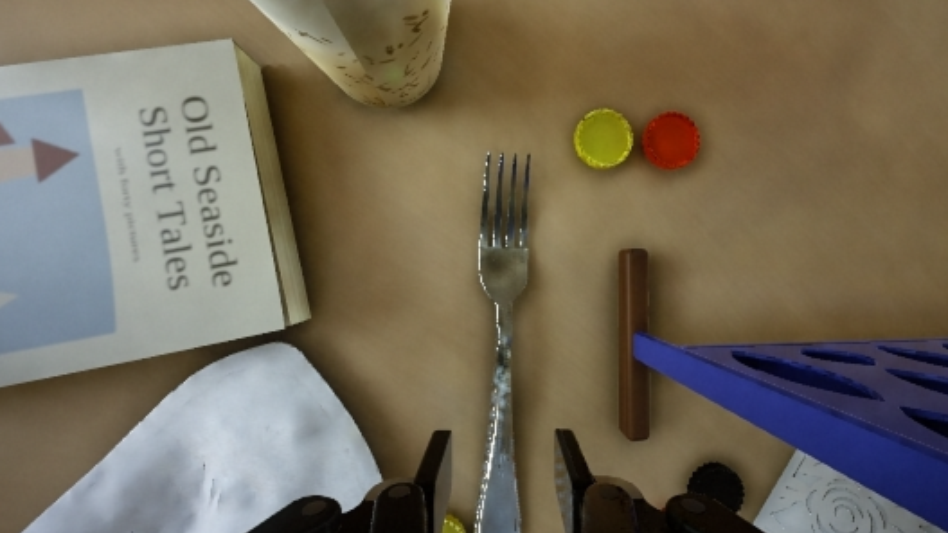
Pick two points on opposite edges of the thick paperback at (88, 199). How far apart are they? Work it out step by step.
Actual size ≈ 12.9 cm
Edge pixels: (62, 59), (119, 363)
Size in pixels = √((119 - 62)² + (363 - 59)²) = 309 px
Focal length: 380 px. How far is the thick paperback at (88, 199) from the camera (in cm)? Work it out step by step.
Distance = focal length · actual size / size in pixels = 380 · 12.9 / 309 = 15.9 cm
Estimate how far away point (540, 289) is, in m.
0.206
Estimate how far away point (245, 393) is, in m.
0.170
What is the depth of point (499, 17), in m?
0.205
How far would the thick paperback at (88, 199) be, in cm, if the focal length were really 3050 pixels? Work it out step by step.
Distance = focal length · actual size / size in pixels = 3050 · 12.9 / 309 = 127.3 cm
